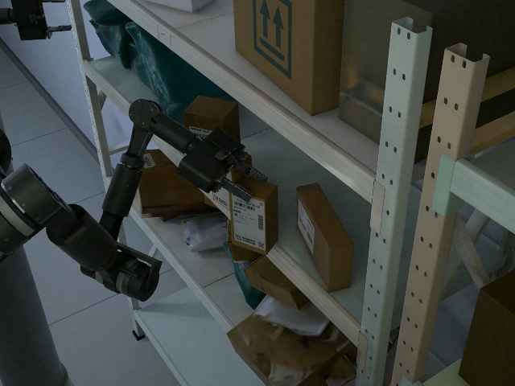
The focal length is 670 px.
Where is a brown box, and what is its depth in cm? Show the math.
Location: (326, 257)
Endpoints: (299, 186), (350, 287)
Size in pixels = √((350 - 299)² + (287 - 186)²) = 113 px
Physical size ≈ 24.0 cm
Distance = focal length × physical size / size in pixels = 670 × 24.0 / 113 = 142.3 cm
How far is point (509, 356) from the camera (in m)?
1.064
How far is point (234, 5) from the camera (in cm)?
136.7
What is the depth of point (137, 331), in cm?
304.9
